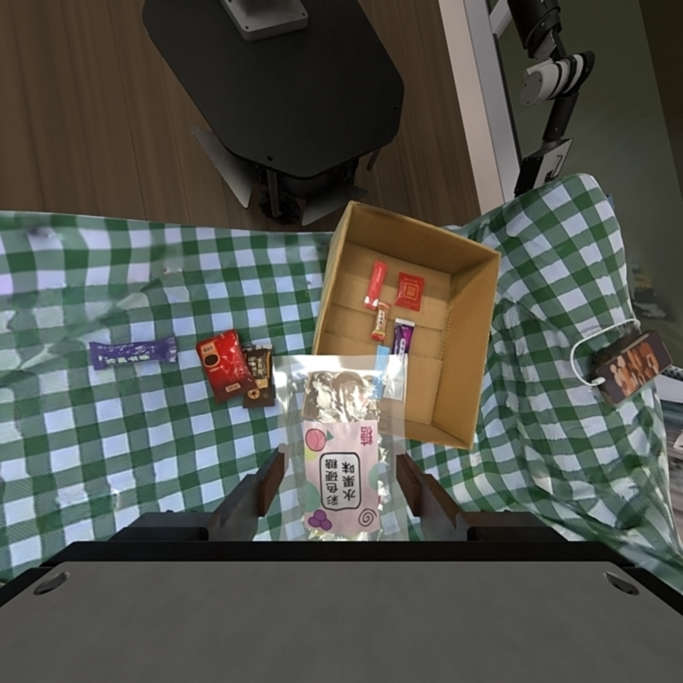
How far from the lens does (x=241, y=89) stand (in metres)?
0.452

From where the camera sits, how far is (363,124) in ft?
1.708

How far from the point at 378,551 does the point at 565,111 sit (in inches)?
35.82

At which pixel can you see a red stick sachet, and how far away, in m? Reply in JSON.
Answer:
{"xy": [379, 268], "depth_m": 0.401}

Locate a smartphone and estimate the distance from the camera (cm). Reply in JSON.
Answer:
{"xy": [636, 373], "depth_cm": 35.2}

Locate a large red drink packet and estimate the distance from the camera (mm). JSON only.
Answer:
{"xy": [221, 353], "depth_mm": 338}

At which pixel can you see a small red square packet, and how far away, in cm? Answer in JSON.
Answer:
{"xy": [407, 296], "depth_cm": 40.6}

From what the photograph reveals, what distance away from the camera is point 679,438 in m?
0.470

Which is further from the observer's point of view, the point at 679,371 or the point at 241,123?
the point at 679,371

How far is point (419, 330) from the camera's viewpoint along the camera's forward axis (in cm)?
42.2

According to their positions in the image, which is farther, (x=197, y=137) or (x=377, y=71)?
(x=197, y=137)

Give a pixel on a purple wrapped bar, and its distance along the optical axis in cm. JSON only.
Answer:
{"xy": [99, 360], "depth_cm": 30.7}

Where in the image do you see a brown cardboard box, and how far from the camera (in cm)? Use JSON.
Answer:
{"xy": [452, 273], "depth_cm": 43.3}

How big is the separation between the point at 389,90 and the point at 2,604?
2.942 feet

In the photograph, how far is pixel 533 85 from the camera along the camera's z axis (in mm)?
455

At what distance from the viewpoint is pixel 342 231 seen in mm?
292

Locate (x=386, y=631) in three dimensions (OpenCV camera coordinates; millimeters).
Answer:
(8, 51, 36)

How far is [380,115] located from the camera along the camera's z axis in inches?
21.03

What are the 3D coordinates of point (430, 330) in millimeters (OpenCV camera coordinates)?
(184, -23, 426)

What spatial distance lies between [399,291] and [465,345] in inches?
6.05

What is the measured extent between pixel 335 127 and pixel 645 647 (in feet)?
2.425

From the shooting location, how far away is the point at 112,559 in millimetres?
49
